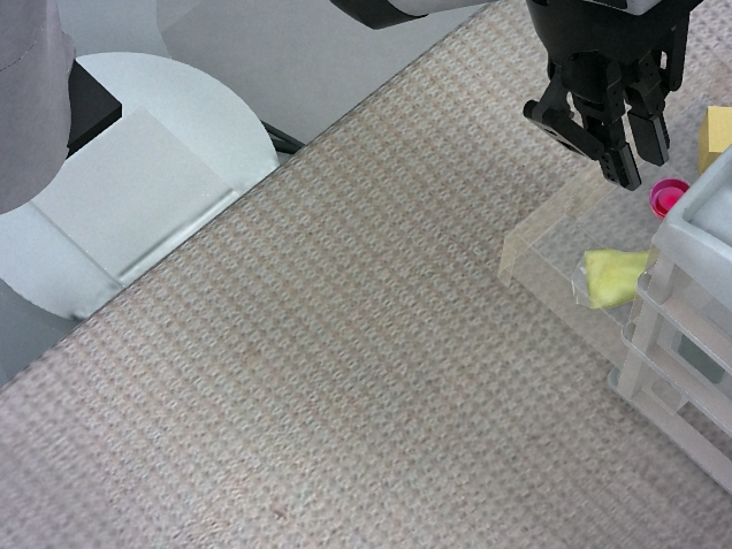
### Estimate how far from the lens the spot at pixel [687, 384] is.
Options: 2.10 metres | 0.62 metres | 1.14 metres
2.10 metres

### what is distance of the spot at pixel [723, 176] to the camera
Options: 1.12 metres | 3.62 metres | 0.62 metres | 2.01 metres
2.01 metres

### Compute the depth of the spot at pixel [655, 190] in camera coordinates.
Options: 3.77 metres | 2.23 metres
2.23 metres

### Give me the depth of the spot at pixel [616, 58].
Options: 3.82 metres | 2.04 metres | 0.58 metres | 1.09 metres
2.04 metres

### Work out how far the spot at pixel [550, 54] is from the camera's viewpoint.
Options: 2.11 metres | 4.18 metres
2.11 metres

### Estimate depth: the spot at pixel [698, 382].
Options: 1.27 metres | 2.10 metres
2.10 metres

